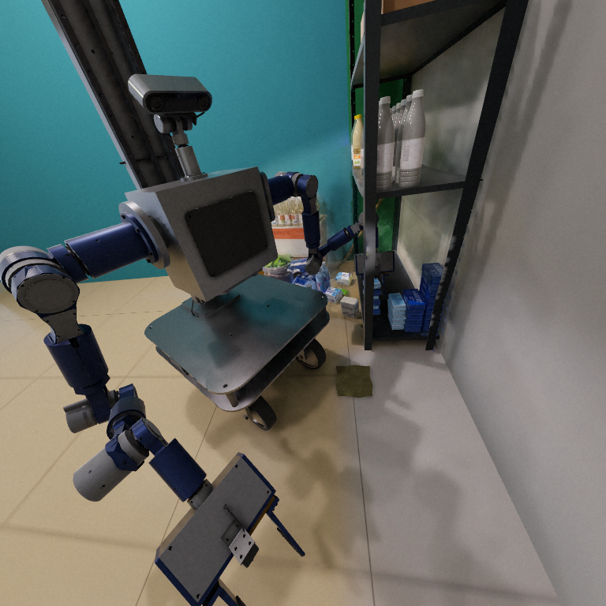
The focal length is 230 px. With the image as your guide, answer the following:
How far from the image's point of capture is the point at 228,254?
0.618m

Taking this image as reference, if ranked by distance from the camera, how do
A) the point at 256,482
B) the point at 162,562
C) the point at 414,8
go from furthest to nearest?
the point at 414,8 > the point at 256,482 > the point at 162,562

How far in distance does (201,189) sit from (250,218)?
5.76 inches

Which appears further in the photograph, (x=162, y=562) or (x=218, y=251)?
(x=218, y=251)

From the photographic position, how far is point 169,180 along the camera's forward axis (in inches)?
28.42

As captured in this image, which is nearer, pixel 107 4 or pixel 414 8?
pixel 414 8

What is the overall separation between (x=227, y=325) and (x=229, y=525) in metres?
0.558

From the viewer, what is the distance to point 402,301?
3.268 ft

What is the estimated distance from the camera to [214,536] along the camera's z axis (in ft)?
1.102

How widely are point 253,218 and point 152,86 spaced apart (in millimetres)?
308

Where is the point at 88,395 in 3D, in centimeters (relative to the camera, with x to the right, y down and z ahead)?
(-45.6, 19.7, 49.8)

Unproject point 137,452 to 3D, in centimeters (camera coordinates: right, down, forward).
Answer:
(-24.0, 21.7, 33.9)

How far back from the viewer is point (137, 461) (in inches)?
13.46

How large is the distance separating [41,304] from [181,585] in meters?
0.457

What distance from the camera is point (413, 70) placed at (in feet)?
3.702

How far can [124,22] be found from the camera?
539 millimetres

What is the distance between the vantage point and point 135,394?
0.556 meters
